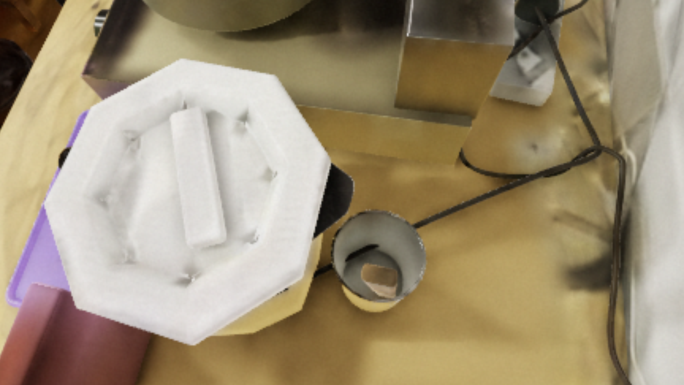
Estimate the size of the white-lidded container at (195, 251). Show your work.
Real size: about 13.1 cm
Edges: (155, 333), (240, 69)
Size in pixels = sqrt((240 - 155)^2 + (333 - 69)^2) = 277 px
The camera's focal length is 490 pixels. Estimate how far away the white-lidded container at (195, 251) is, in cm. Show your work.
Depth = focal length * real size / size in pixels = 490 * 13.1 / 277 = 23.2 cm
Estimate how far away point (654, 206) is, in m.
0.35
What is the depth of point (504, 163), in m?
0.44
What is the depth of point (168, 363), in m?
0.40
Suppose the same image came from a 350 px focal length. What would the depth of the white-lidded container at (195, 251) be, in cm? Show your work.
Depth = focal length * real size / size in pixels = 350 * 13.1 / 277 = 16.6 cm
